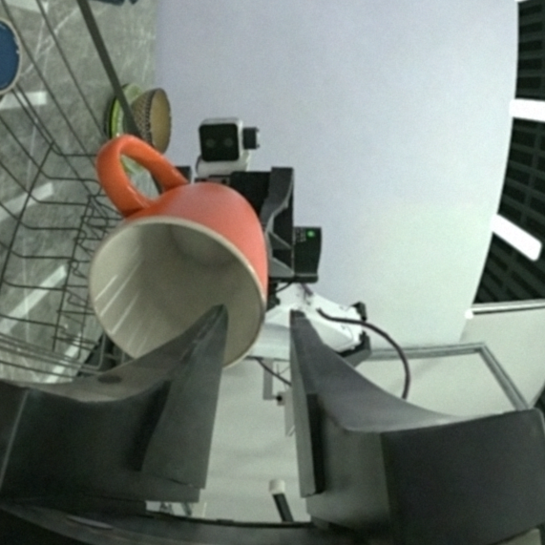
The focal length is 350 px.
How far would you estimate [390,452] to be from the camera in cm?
2.7

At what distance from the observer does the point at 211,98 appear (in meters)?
0.69

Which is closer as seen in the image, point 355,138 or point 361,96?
point 361,96

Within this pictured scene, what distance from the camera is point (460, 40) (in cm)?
59.9

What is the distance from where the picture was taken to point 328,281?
90.4cm

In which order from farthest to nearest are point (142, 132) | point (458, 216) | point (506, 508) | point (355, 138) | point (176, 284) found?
point (458, 216), point (355, 138), point (142, 132), point (176, 284), point (506, 508)

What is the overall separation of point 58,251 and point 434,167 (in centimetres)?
79.0

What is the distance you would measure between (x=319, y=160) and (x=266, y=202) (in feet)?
1.74

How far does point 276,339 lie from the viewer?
58.7 cm

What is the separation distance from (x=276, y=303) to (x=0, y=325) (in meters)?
0.33

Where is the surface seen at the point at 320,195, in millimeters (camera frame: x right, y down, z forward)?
(112, -180, 796)

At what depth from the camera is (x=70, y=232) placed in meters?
0.40

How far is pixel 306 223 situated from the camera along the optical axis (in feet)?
2.73

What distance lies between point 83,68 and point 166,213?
401mm

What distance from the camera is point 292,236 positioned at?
0.978ft

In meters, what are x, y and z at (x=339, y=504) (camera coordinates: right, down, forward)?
(0.010, 0.036, 0.046)

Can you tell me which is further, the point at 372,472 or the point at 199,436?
the point at 199,436
